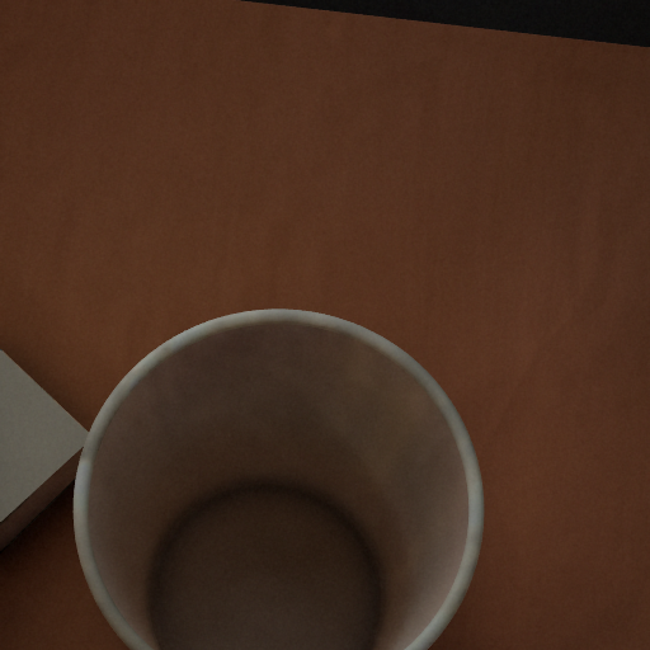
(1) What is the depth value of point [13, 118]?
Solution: 71.0 cm
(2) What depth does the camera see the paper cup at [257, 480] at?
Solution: 67.5 cm
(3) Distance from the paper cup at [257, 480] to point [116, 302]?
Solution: 6.3 cm
